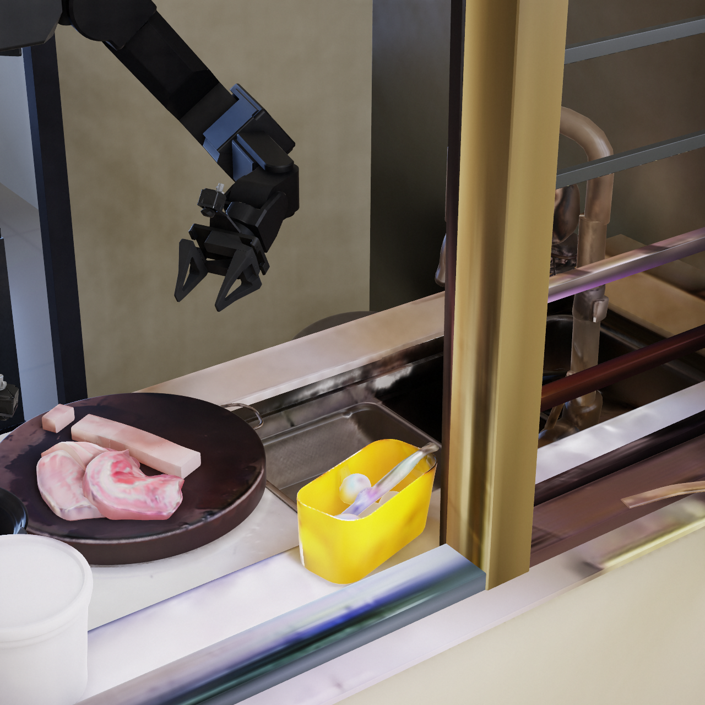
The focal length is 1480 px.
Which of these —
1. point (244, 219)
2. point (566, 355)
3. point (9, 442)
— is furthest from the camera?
point (566, 355)

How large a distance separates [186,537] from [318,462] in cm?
44.1

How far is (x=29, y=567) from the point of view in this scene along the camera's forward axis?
1211 mm

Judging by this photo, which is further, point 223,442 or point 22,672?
point 223,442

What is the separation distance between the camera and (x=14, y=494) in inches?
67.12

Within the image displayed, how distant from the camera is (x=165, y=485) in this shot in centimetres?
167.7

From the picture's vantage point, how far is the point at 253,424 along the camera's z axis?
2001 millimetres

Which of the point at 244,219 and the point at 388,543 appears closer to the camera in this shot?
the point at 388,543

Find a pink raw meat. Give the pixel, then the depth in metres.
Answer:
[115,482], 1.661 metres

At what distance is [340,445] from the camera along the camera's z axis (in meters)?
2.08

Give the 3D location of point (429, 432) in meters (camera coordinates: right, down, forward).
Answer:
(0.114, 0.119, 2.198)

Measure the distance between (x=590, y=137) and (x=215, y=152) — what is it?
0.71m

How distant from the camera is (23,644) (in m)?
1.15

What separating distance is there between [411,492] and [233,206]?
2.303 ft

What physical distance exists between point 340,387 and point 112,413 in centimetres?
35.7

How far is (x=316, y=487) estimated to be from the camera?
4.565 feet

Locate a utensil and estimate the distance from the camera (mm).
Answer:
[372,495], 1389 mm

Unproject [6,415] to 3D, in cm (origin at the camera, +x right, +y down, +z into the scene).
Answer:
(-34.8, 6.3, 148.6)

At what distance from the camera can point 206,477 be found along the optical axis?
5.702 feet
